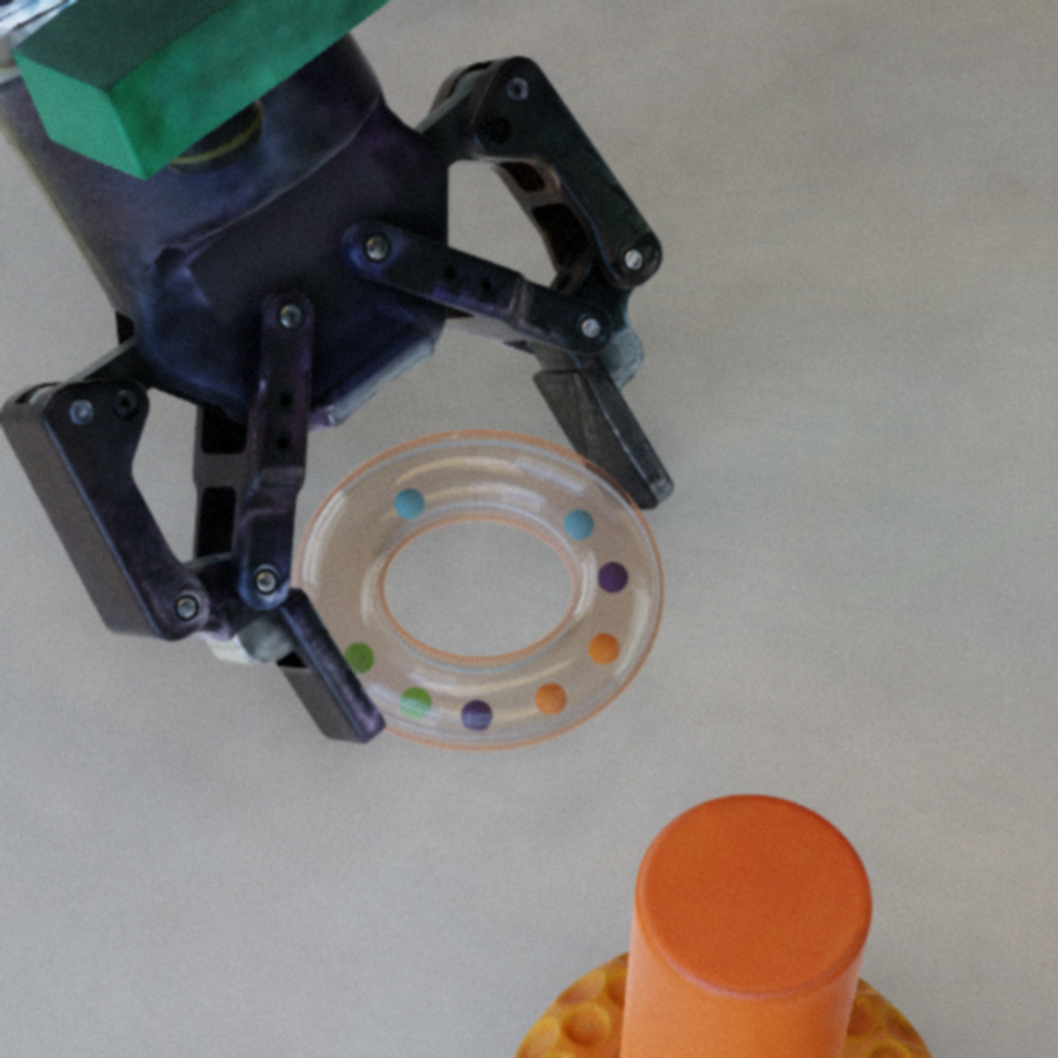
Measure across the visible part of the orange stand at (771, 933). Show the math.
Physical size ≈ 3.9 cm
Edge pixels: (631, 921), (865, 941)
Apparent size = √((865 - 631)² + (941 - 921)²) = 235 px
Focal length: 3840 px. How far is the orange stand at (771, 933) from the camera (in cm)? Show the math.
Distance = focal length × physical size / apparent size = 3840 × 3.9 / 235 = 63.7 cm
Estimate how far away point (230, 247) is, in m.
0.819
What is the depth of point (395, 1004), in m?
0.849
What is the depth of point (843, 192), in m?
0.972
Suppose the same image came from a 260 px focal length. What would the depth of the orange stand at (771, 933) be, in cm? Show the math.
Distance = focal length × physical size / apparent size = 260 × 3.9 / 235 = 4.3 cm
